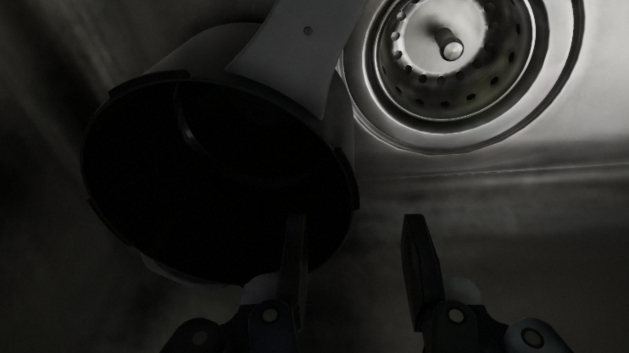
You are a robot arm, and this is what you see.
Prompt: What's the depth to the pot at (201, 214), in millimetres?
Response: 220 mm.

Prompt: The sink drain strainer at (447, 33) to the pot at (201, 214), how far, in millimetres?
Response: 170 mm.

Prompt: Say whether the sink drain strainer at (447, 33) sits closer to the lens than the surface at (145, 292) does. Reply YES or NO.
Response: YES.

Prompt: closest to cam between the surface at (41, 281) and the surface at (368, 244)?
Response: The surface at (41, 281).

